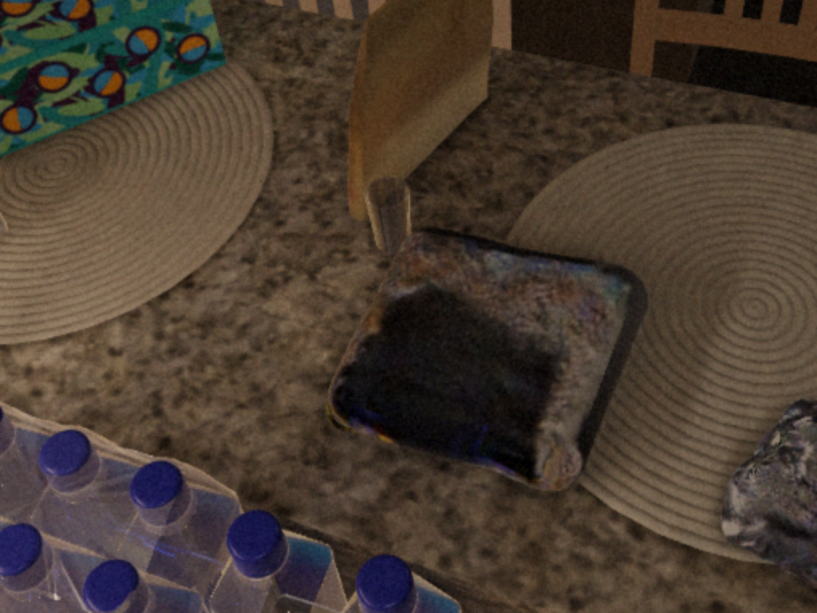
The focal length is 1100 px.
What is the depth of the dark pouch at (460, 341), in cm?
71.1
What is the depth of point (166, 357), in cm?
76.6
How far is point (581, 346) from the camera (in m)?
0.686
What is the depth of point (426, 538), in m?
0.661
